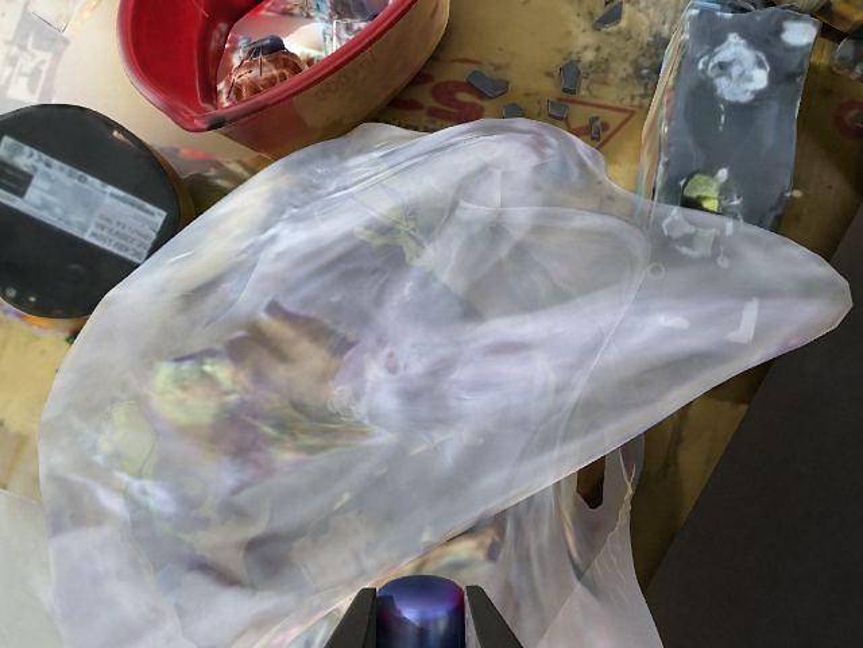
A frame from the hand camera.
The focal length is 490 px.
### In this picture, the grey chip at pixel 571,78 is left of the gripper or right?
Right, I think.

### Compute the up-down displacement of the grey chip at pixel 571,78 from the gripper's pointing axis in the end effector's frame.
Go 146mm up.

### fingertips to the grey chip at pixel 571,78, forward component along the gripper's axis only?
Around 253mm to go.

